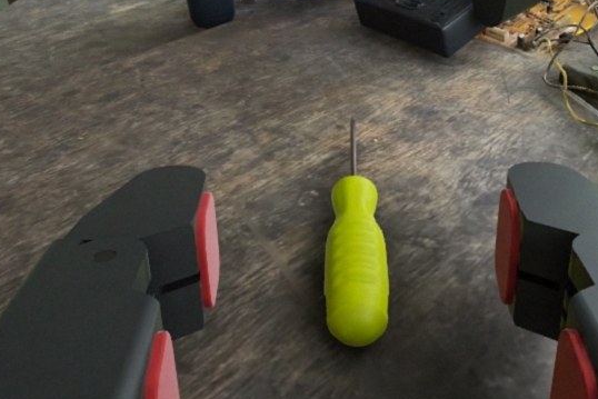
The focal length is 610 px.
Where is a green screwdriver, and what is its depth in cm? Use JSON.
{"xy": [351, 290], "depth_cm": 21.0}
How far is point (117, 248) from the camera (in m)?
0.163
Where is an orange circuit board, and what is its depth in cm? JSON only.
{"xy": [578, 8], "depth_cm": 47.2}
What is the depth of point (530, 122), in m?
0.352
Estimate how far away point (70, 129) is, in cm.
35.4
